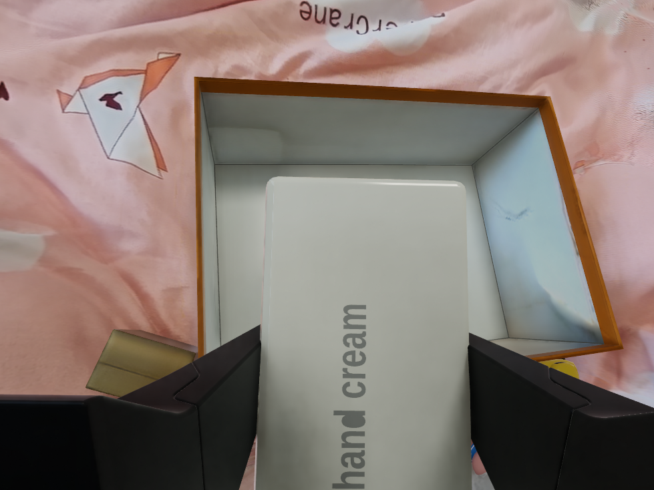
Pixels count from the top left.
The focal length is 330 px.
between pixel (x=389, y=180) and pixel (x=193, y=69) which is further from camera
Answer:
Pixel (x=193, y=69).
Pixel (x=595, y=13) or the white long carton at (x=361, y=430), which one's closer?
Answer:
The white long carton at (x=361, y=430).
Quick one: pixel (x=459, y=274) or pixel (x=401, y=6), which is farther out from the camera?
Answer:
Pixel (x=401, y=6).
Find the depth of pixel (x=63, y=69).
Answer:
Approx. 293mm.
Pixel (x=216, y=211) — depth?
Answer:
Approx. 318mm.
